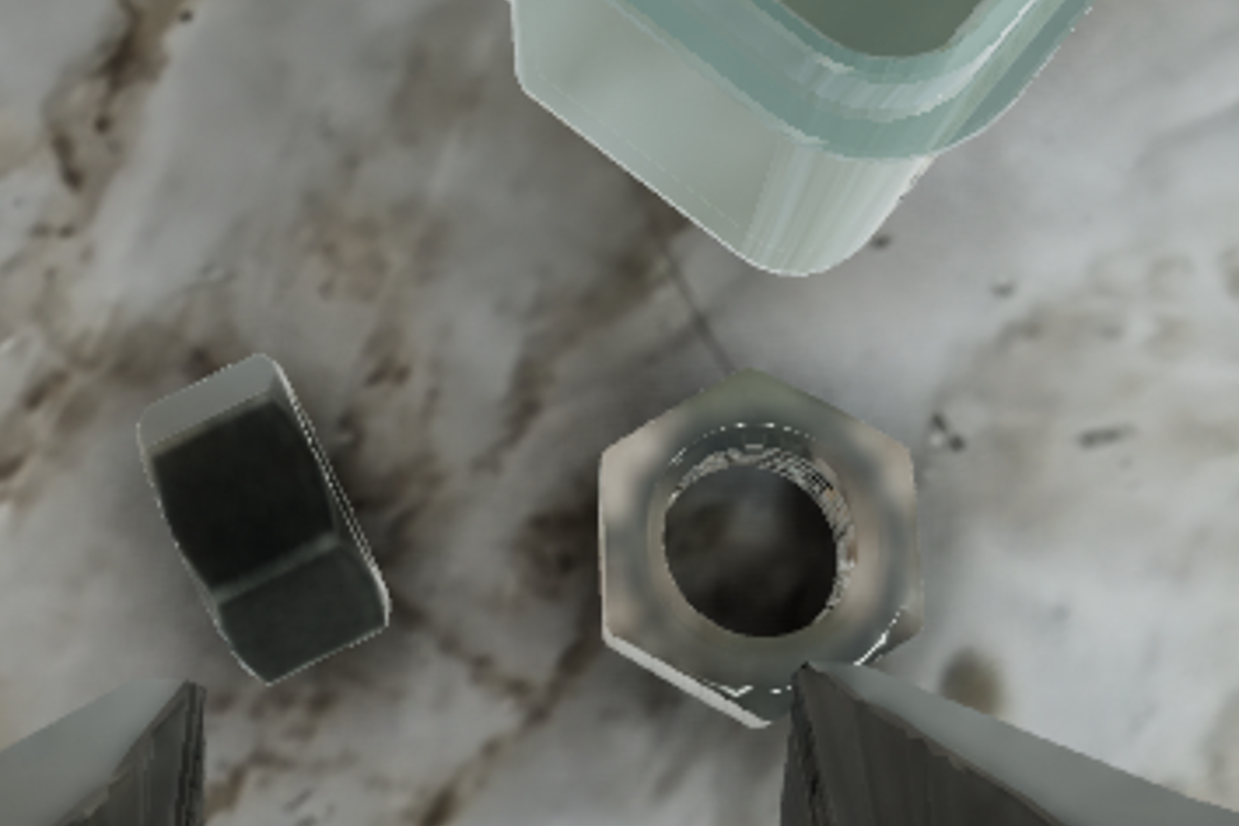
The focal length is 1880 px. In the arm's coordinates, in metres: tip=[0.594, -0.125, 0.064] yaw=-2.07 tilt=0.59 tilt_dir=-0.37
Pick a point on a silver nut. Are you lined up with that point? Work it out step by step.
Silver nut: at (876, 565)
Spot straight below the gripper: (502, 777)
Offset right in the image ≈ 0.028 m
Offset up in the image ≈ 0.014 m
Image right, in the arm's axes = (cos(yaw), sin(yaw)) = (cos(-2.07), sin(-2.07)) = (-0.479, -0.878)
Image up, in the arm's axes = (-sin(yaw), cos(yaw)) = (0.878, -0.479)
Move = offset right · image right + offset up · image up = 0.028 · (-0.479, -0.878) + 0.014 · (0.878, -0.479) = (-0.001, -0.031) m
Target = tip + move = (0.594, -0.125) + (-0.001, -0.031) = (0.593, -0.156) m
Distance to move = √((-0.001)² + (-0.031)²) = 0.031 m
Lined up (within 0.02 m)? 0.031 ≥ 0.02, so no
